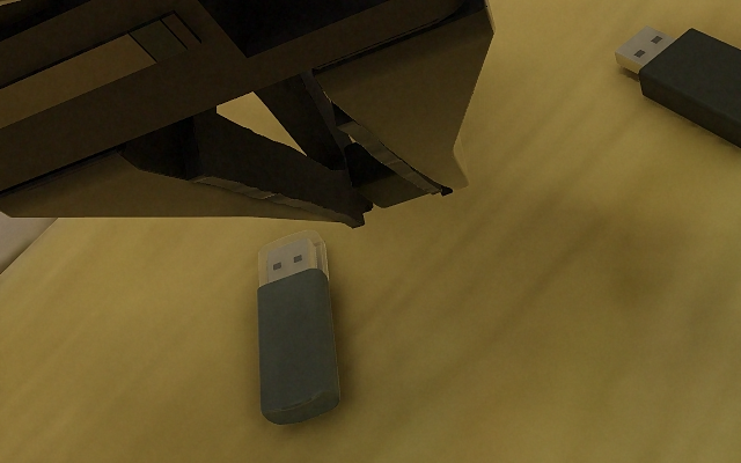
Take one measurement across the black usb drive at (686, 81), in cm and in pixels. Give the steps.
Real size ≈ 2.1 cm
Edges: (671, 110), (711, 37)
Size in pixels = sqrt((711 - 671)^2 + (110 - 37)^2) = 83 px
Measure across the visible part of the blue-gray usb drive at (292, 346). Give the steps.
Real size ≈ 1.9 cm
Edges: (258, 350), (334, 343)
Size in pixels = sqrt((334 - 258)^2 + (350 - 343)^2) = 76 px
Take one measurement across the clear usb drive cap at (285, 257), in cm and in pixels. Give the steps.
Real size ≈ 1.8 cm
Edges: (258, 261), (326, 253)
Size in pixels = sqrt((326 - 258)^2 + (261 - 253)^2) = 68 px
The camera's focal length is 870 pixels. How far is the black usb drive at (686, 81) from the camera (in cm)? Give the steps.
Distance = focal length * real size / size in pixels = 870 * 2.1 / 83 = 22.0 cm
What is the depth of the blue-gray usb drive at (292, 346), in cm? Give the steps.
Distance = focal length * real size / size in pixels = 870 * 1.9 / 76 = 21.8 cm
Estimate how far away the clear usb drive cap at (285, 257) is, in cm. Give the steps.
Distance = focal length * real size / size in pixels = 870 * 1.8 / 68 = 23.0 cm
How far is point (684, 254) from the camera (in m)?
0.19
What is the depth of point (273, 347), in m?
0.21
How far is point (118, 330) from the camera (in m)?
0.25
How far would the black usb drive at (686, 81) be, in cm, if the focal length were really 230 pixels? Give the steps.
Distance = focal length * real size / size in pixels = 230 * 2.1 / 83 = 5.8 cm
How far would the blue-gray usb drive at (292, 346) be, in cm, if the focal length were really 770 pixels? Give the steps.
Distance = focal length * real size / size in pixels = 770 * 1.9 / 76 = 19.2 cm
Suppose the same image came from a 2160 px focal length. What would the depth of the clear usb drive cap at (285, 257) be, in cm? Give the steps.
Distance = focal length * real size / size in pixels = 2160 * 1.8 / 68 = 57.2 cm
